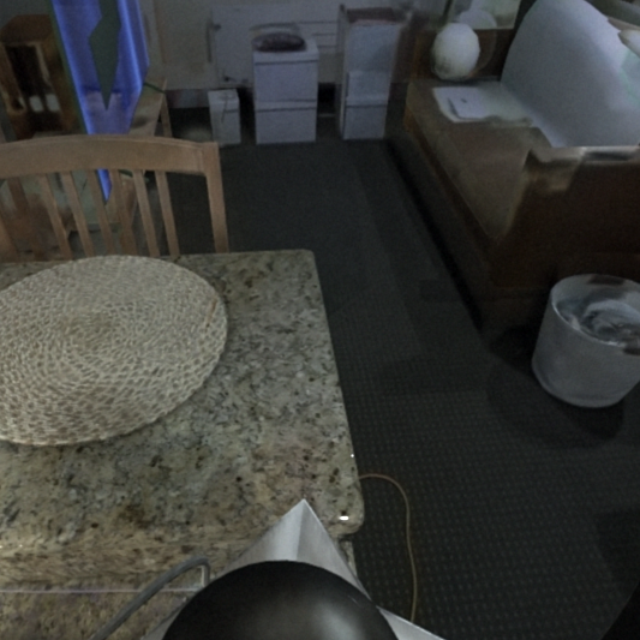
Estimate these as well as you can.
* **sensor-to-frosted white bin at x=599, y=347 distance (centimeters):** 168.9
* **depth of the round placemat at x=119, y=346 (centimeters):** 67.9
* **the point at x=24, y=578 range from camera (centimeters):** 54.4
* **direct distance the frosted white bin at x=599, y=347–the round placemat at x=119, y=346 (centimeters):** 154.9
